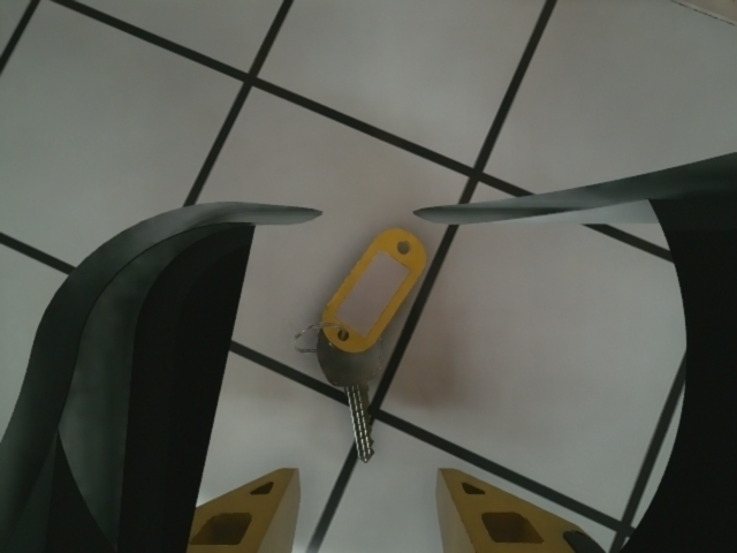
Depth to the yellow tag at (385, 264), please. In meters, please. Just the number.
0.123

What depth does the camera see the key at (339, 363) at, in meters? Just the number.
0.120

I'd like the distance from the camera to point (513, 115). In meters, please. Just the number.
0.131

